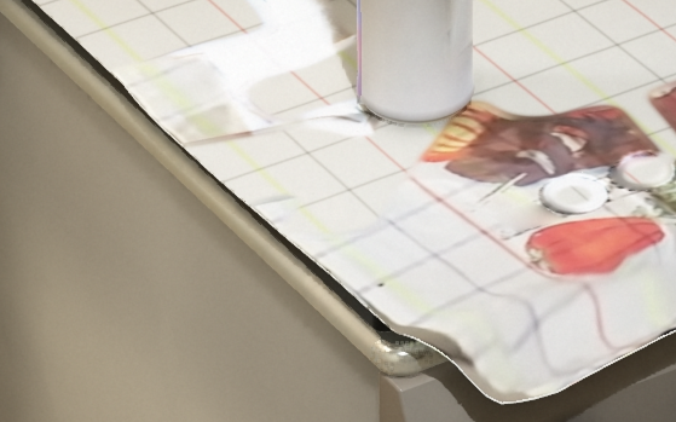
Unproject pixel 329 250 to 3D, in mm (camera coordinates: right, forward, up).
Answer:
(-4, 2070, -20)

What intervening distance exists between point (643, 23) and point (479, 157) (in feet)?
0.537

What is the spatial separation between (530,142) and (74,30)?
276 millimetres

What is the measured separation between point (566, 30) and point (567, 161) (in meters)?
0.131

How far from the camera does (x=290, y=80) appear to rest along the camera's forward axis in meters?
2.205

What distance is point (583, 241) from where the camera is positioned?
2075mm

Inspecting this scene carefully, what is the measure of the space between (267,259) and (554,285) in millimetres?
160

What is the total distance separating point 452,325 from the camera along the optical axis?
2.019 meters

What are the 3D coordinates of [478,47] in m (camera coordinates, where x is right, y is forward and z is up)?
(0.078, 2.231, 0.090)

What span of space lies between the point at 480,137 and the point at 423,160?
38 mm

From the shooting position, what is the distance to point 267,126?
216.8 centimetres

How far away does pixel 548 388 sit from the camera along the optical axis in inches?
80.06

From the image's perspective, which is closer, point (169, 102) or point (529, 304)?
point (529, 304)

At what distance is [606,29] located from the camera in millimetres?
2244

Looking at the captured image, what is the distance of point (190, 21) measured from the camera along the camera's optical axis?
225.8 centimetres

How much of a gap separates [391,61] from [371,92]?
1.10 inches

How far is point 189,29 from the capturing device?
7.382 feet

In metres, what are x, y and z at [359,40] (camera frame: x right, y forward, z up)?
(0.012, 2.159, 0.091)

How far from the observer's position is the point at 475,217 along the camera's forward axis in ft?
6.869
